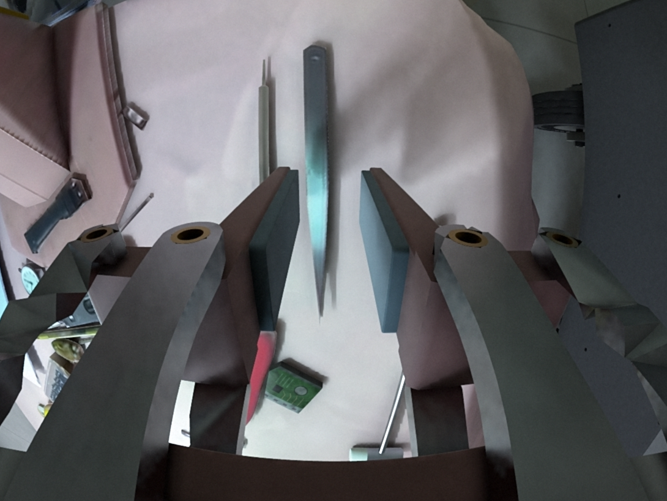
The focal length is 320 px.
> what depth is the small green block at [284, 376] at
The distance from the camera to the small green block at [284, 376] comes out to 14.7 centimetres.
> How far from the camera would you say the steel tweezers at [319, 226] is?
Along the camera's viewing axis, the steel tweezers at [319, 226] are 12.4 centimetres out.
> The black clip at [49, 220] is how far from the camera?
Measured from the camera, the black clip at [49, 220] is 11.7 centimetres away.
> Which object lies further away from the lens, the thin pin punch at [264, 145] or the spot at [60, 358]?
Checking the thin pin punch at [264, 145] against the spot at [60, 358], the farther from the camera turns out to be the spot at [60, 358].
> How far does the camera sit from the spot at [89, 222]?
The spot at [89, 222] sits 12.2 centimetres from the camera.
> Need depth of the spot at [184, 487] from the camera.
The picture puts the spot at [184, 487] at a depth of 1.6 centimetres.
> What's the z-distance of the spot at [624, 380] from the camera?
The distance between the lens and the spot at [624, 380] is 19.5 centimetres.
